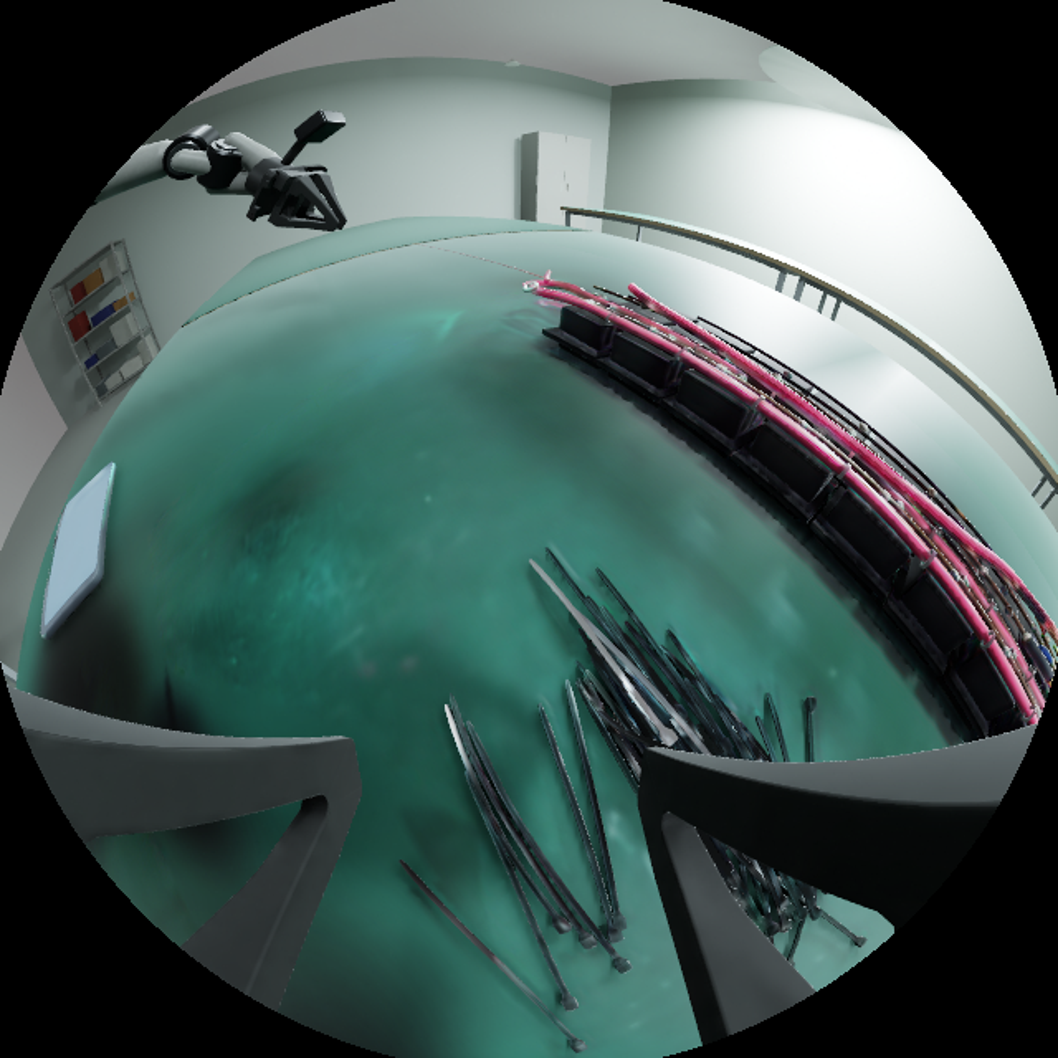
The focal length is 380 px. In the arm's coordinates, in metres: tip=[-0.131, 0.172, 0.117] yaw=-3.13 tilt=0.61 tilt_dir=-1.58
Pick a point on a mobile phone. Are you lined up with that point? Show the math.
Mobile phone: at (104, 486)
Where the gripper would land if lowered straight down: (503, 782)
Gap right in the image ≈ -0.319 m
Gap up in the image ≈ 0.121 m
Image right, in the arm's axes = (cos(yaw), sin(yaw)) = (cos(-3.13), sin(-3.13)) = (-1.000, -0.012)
Image up, in the arm's axes = (-sin(yaw), cos(yaw)) = (0.012, -1.000)
Move = gap right × image right + gap up × image up = -0.319 × (-1.000, -0.012) + 0.121 × (0.012, -1.000) = (0.320, -0.117) m
Goal = tip + move = (-0.131, 0.172) + (0.320, -0.117) = (0.189, 0.055) m
Distance to move = √(0.320² + (-0.117)²) = 0.341 m
Lined up (within 0.02 m)? 0.341 ≥ 0.02, so no
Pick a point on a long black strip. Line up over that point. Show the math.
Long black strip: at (690, 382)
Where the gripper would land if lowered straight down: (503, 782)
Gap right in the image ≈ 0.090 m
Gap up in the image ≈ 0.166 m
Image right, in the arm's axes = (cos(yaw), sin(yaw)) = (cos(-3.13), sin(-3.13)) = (-1.000, -0.012)
Image up, in the arm's axes = (-sin(yaw), cos(yaw)) = (0.012, -1.000)
Move = gap right × image right + gap up × image up = 0.090 × (-1.000, -0.012) + 0.166 × (0.012, -1.000) = (-0.088, -0.167) m
Goal = tip + move = (-0.131, 0.172) + (-0.088, -0.167) = (-0.219, 0.005) m
Distance to move = √((-0.088)² + (-0.167)²) = 0.189 m
Lined up to begin with (within 0.02 m)? 0.189 ≥ 0.02, so no
